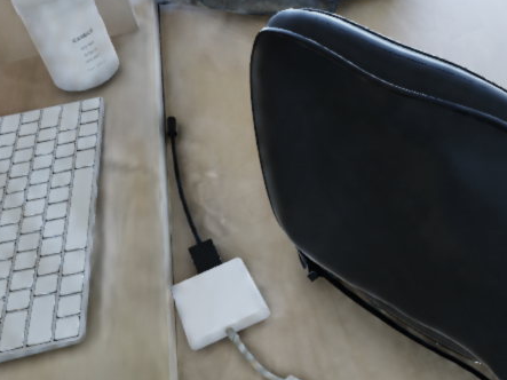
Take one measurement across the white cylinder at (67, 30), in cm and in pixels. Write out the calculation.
Actual size ≈ 6.4 cm
Edge pixels: (36, 47), (99, 15)
Size in the image = √((99 − 36)² + (47 − 15)²) = 71 px
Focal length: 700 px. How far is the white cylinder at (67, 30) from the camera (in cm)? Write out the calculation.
Distance from the camera = focal length × actual size / size in the image = 700 × 6.4 / 71 = 63.1 cm
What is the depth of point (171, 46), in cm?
73.3
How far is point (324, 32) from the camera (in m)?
0.35
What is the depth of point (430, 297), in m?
0.36
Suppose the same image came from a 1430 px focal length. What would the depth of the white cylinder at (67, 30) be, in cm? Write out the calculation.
Distance from the camera = focal length × actual size / size in the image = 1430 × 6.4 / 71 = 128.9 cm
